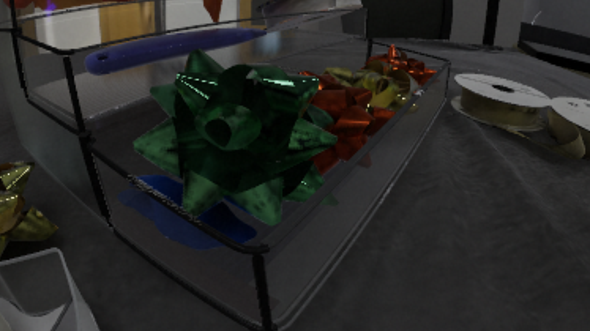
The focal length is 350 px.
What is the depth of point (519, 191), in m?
0.137
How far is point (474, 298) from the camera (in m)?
0.091
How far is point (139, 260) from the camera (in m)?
0.102
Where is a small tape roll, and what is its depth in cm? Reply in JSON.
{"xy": [16, 317], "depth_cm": 6.6}
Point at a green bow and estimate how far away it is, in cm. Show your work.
Position in the image: (267, 148)
Opposite edges: (164, 120), (315, 163)
Span in pixels = sqrt((315 - 164)^2 + (163 - 120)^2) = 157 px
Real span ≈ 4.8 cm
Depth = focal length * real span / span in pixels = 350 * 4.8 / 157 = 10.7 cm
